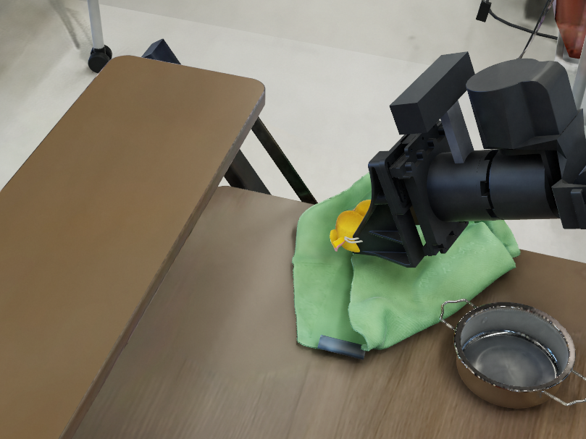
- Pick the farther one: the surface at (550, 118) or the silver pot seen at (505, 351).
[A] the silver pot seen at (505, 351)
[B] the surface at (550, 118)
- A
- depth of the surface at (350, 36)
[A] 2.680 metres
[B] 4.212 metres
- A
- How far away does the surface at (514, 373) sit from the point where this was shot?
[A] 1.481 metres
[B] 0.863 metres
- B
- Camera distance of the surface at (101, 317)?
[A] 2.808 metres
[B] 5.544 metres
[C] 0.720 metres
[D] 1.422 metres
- C
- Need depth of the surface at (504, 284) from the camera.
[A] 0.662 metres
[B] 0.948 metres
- B
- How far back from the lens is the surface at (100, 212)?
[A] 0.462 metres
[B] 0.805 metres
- B
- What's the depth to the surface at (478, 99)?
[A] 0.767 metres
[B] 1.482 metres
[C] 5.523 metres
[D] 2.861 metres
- A
